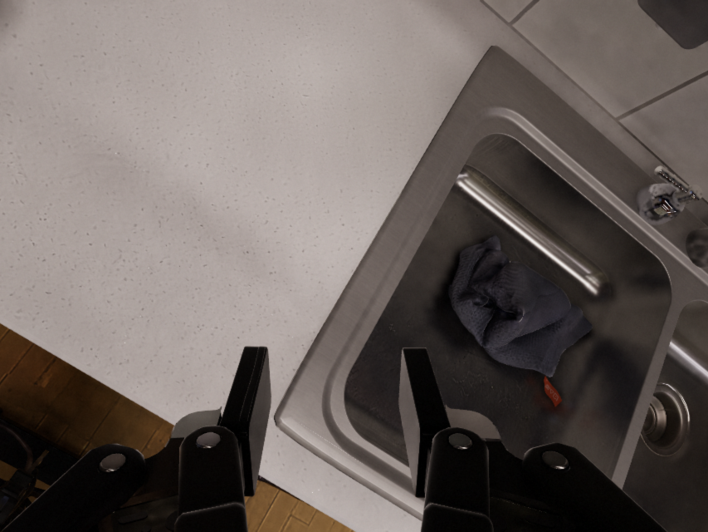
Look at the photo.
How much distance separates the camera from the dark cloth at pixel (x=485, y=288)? approximately 0.702 m
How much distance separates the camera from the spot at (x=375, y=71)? approximately 0.591 m
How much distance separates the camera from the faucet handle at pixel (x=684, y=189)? approximately 0.657 m
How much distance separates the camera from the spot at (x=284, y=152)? approximately 0.533 m
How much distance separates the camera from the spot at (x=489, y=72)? approximately 0.648 m
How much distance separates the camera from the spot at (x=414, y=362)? approximately 0.142 m
